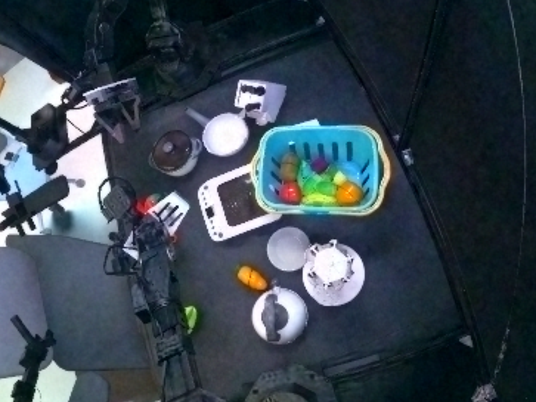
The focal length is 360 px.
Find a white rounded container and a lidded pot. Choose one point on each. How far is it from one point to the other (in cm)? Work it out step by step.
White rounded container: at (296, 322), depth ≈ 73.8 cm
Lidded pot: at (166, 157), depth ≈ 87.6 cm
Difference across the image ≈ 48.4 cm
Depth difference = 87.6 - 73.8 = 13.8 cm
Straight-line distance = sqrt(difference across the image^2 + depth difference^2) = sqrt(48.4^2 + 13.8^2) = 50.3 cm
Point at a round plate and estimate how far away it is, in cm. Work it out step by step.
Position in the image: (287, 244)
Edges: (288, 227), (288, 271)
Apparent size = 271 - 227 = 44 px
True size ≈ 10.0 cm
Distance from the camera = focal length * true size / apparent size = 360 * 10.0 / 44 = 81.8 cm
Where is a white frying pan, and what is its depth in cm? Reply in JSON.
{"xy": [225, 138], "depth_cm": 91.2}
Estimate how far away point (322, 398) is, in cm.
71.6
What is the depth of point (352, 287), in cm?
76.4
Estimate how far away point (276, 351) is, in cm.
79.7
